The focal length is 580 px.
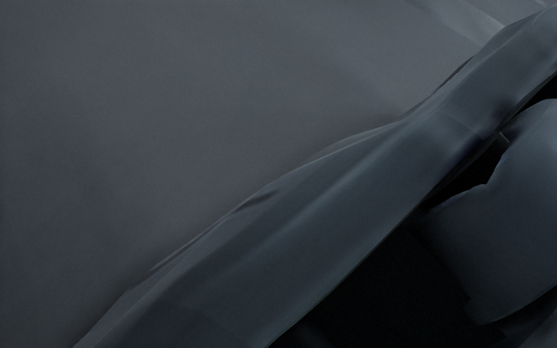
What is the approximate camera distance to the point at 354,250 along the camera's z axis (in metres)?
0.10

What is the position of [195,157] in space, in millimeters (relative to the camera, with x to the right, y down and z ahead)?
(-25, -5, 177)

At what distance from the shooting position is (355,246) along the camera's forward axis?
98mm

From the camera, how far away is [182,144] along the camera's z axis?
0.581 ft

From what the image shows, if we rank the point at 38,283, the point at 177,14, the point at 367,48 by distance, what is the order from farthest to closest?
the point at 367,48, the point at 177,14, the point at 38,283

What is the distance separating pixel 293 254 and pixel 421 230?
29mm

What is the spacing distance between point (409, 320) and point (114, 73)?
116 mm

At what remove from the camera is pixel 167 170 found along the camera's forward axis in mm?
169

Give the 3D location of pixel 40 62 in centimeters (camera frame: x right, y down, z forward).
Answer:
(-6.8, -3.2, 16.7)

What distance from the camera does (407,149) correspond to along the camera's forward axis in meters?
0.11

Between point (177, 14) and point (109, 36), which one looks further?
point (177, 14)

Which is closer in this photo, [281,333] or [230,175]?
[281,333]

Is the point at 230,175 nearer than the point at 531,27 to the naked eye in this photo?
No

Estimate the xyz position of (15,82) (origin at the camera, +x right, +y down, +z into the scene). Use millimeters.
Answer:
(-72, -25, 159)

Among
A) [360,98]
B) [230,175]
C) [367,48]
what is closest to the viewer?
[230,175]

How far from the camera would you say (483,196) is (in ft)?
0.34

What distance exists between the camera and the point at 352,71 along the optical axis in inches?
9.75

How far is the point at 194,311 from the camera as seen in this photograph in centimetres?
8.8

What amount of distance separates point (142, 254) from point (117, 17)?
87 millimetres

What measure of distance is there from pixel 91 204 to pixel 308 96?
0.330 ft

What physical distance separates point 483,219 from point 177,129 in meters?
0.10

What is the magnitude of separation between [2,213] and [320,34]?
157 mm

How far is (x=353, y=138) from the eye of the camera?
0.660ft
